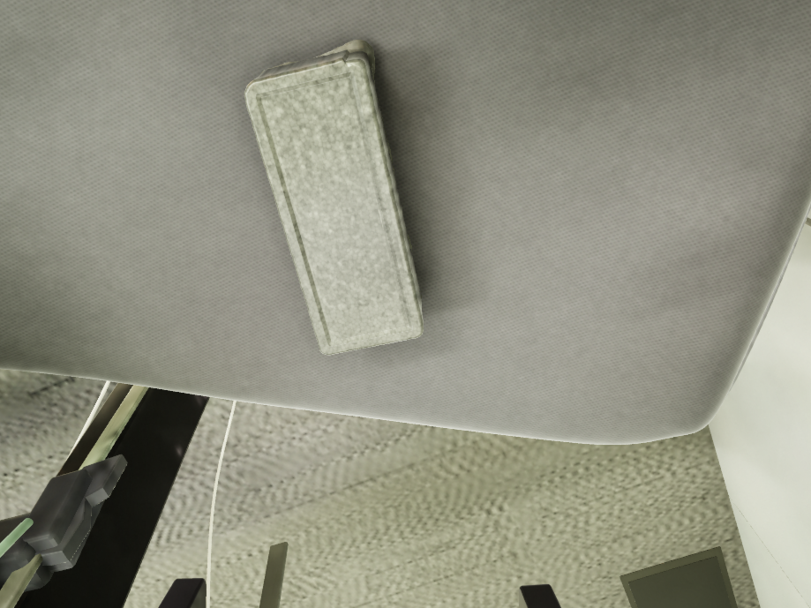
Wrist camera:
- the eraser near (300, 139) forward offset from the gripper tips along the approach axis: 0.086 m
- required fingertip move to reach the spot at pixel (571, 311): 0.097 m to the right, 0.053 m up and 0.145 m forward
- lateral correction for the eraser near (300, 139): Left
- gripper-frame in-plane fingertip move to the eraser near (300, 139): 0.029 m to the left and 0.129 m up
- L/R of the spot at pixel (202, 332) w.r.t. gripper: Left
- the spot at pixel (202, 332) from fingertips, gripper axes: 0.089 m to the left, 0.042 m up and 0.155 m forward
